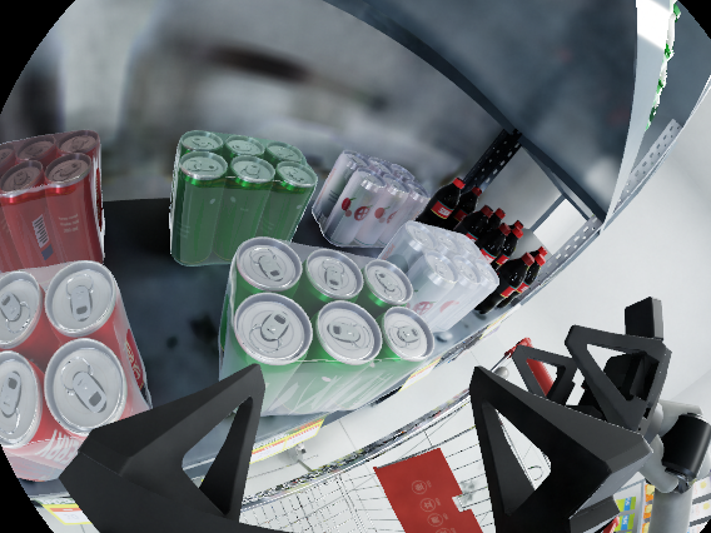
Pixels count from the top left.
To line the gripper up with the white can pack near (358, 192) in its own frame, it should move 17 millimetres left and 44 millimetres up.
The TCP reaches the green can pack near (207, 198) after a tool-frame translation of 167 millimetres left, 64 millimetres up and 177 millimetres forward.
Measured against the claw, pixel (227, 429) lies left.
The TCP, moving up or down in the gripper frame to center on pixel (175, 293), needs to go 39 millimetres down.
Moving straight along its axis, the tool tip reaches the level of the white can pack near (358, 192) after 353 millimetres.
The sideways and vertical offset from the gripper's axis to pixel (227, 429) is 138 millimetres left and 135 millimetres down.
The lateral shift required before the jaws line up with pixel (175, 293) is 229 millimetres left.
